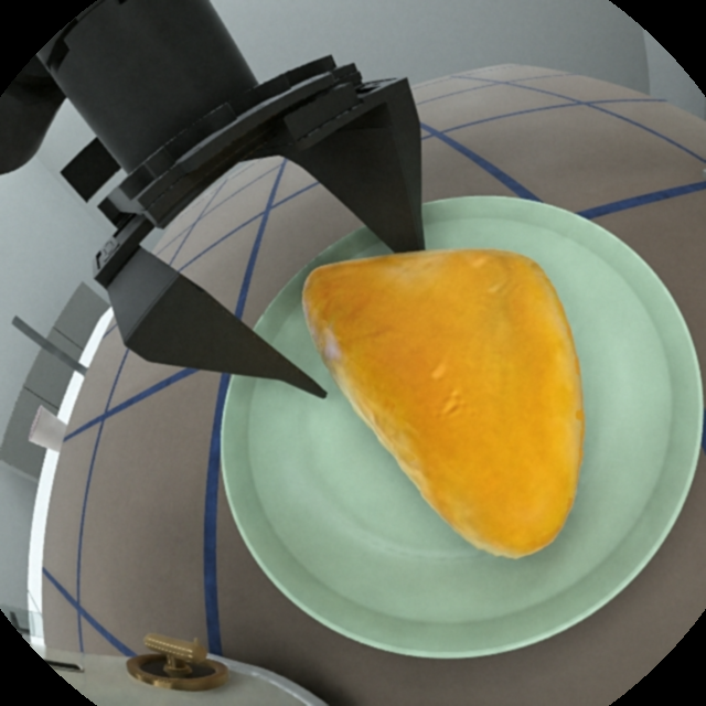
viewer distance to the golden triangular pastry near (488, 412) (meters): 0.07
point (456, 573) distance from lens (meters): 0.07
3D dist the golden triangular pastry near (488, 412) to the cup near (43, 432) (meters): 0.76
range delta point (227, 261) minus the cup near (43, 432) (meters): -0.06
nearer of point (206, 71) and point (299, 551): point (206, 71)
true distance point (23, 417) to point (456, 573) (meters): 1.82
